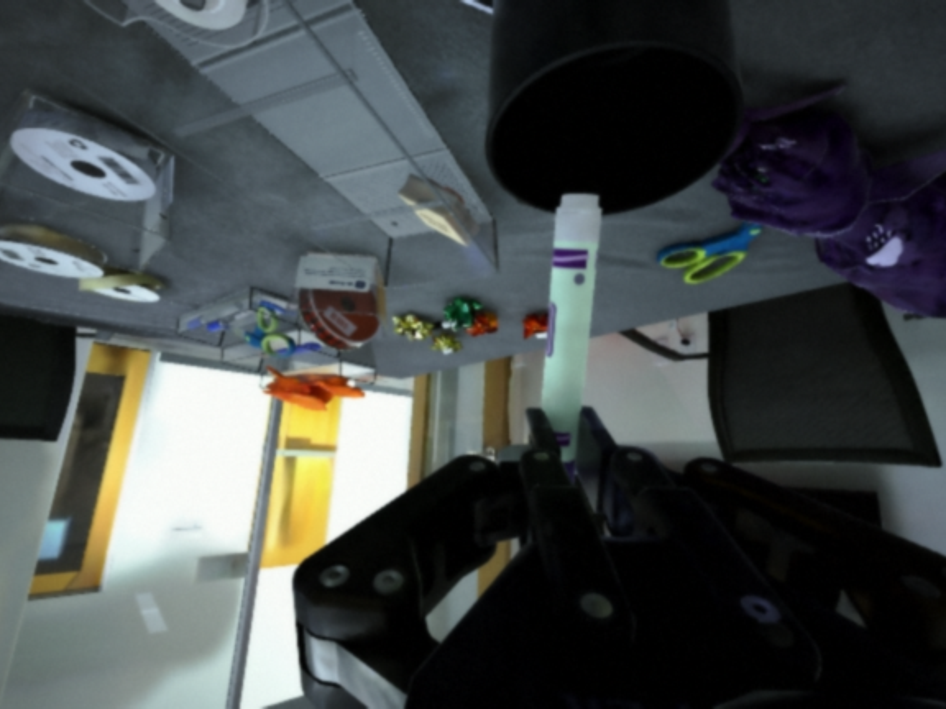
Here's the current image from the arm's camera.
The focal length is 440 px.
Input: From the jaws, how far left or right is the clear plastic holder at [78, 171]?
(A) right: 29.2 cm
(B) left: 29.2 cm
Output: B
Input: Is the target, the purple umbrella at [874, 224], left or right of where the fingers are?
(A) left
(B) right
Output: B
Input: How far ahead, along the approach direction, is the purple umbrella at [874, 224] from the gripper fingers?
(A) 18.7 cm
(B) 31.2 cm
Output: A
